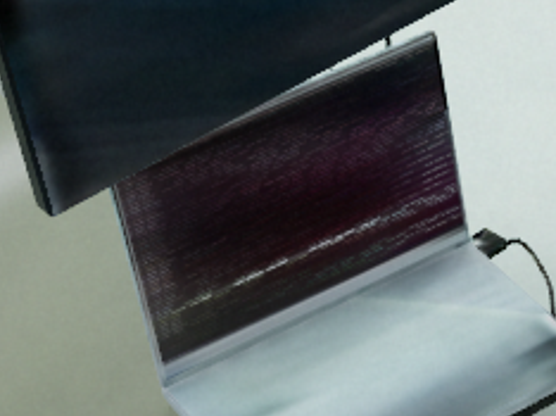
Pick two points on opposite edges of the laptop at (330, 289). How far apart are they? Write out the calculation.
Real size ≈ 35.5 cm
Opposite edges: (157, 376), (467, 221)
Size in the image = √((467 - 157)² + (376 - 221)²) = 347 px
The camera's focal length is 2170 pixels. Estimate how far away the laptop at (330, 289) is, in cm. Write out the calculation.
Depth = focal length × real size / size in the image = 2170 × 35.5 / 347 = 222.0 cm
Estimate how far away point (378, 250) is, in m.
2.175
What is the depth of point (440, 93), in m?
2.148
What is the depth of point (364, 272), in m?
2.174
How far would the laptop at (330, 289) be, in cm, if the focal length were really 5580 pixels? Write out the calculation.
Depth = focal length × real size / size in the image = 5580 × 35.5 / 347 = 570.9 cm
